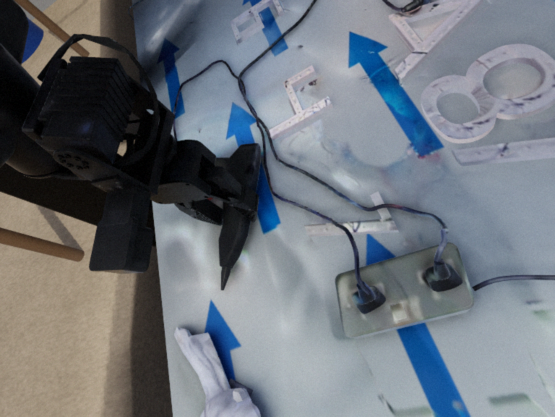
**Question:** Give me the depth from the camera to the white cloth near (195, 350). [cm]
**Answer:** ~42.2 centimeters

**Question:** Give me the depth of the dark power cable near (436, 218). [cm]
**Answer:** ~34.2 centimeters

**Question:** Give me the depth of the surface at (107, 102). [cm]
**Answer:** ~27.1 centimeters

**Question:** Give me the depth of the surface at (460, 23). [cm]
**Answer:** ~45.9 centimeters

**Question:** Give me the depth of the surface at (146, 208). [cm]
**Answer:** ~30.5 centimeters

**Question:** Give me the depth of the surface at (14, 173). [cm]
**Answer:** ~72.1 centimeters

